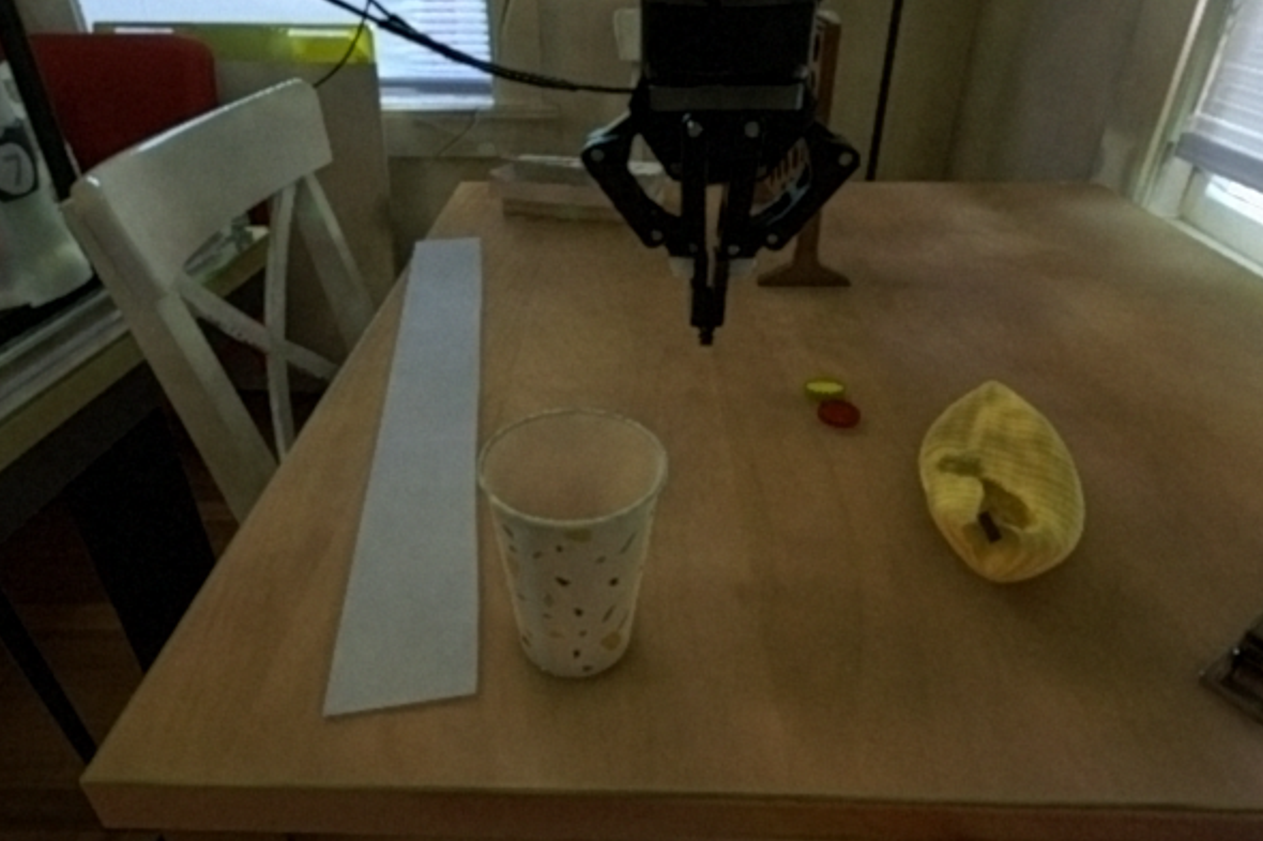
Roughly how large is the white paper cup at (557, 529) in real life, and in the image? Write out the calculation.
True span ≈ 12.7 cm
Edges: (528, 654), (586, 408)
Span in the image = sqrt((586 - 528)^2 + (654 - 408)^2) = 253 px
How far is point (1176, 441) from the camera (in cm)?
56.2
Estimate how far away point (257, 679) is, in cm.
39.2
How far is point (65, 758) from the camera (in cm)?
115.1
